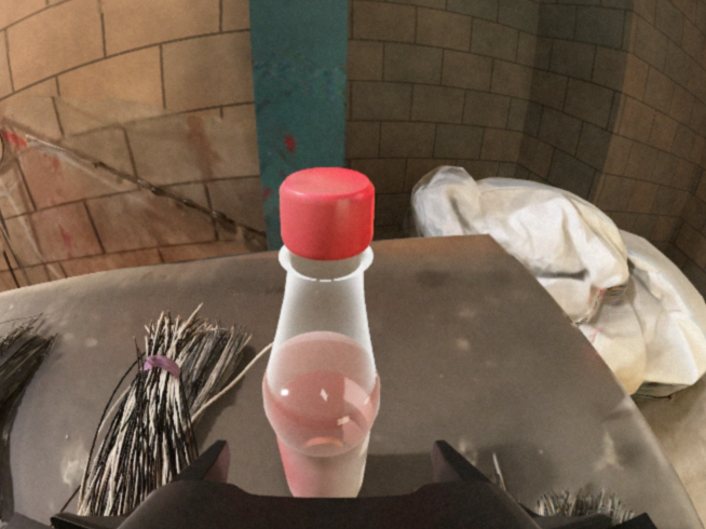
How do I reposition the tool tip sideways and up or down so it's aimed at the spot at pixel (328,487)?
Left: 1 mm, down: 49 mm.

Give the straight-line distance between the spot at pixel (163,322) and the tool tip.
229 mm.

Is the separation between the spot at pixel (172,375) and the tool tip below 280 mm?
Yep.

Quick check: fingertips to the spot at pixel (328,487), along the approach axis, how far?
22 mm.

